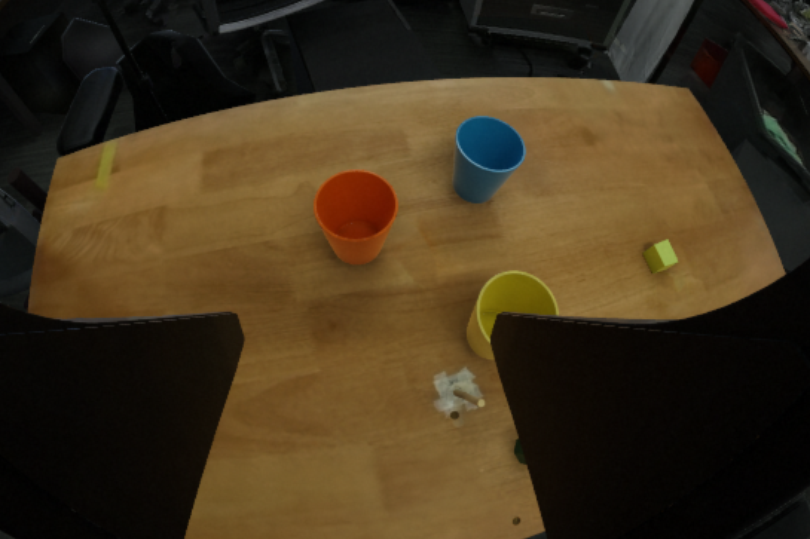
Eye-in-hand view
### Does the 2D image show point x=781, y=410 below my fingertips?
Yes

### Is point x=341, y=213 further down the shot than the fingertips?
No

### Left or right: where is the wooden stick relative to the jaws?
Right

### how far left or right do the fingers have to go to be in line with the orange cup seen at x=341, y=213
Left 3.1 cm

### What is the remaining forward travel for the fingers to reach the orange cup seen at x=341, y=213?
28.8 cm

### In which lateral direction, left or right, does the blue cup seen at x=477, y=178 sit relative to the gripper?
Right

